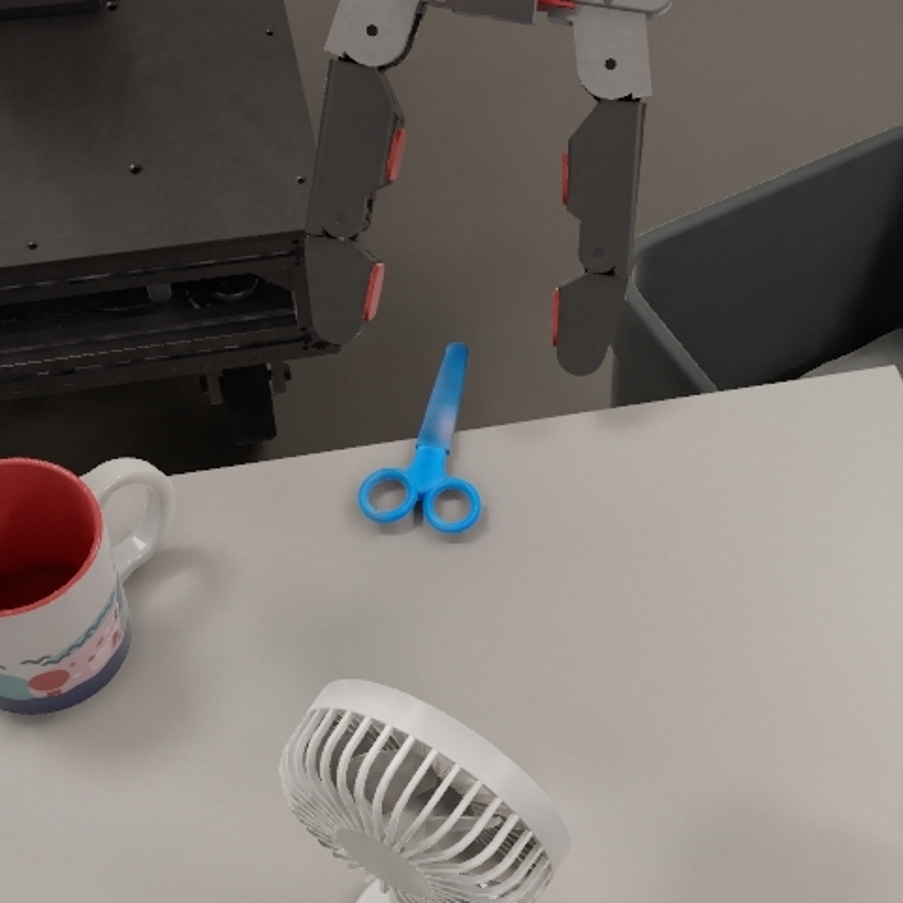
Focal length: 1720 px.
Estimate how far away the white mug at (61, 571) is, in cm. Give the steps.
Physical span ≈ 11.7 cm
Opposite edges: (61, 466), (61, 710)
Apparent span = 710 − 466 = 244 px
Depth = focal length × physical span / apparent span = 1720 × 11.7 / 244 = 82.5 cm
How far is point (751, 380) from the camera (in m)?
1.53
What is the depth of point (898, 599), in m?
0.89
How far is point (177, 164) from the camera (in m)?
1.56
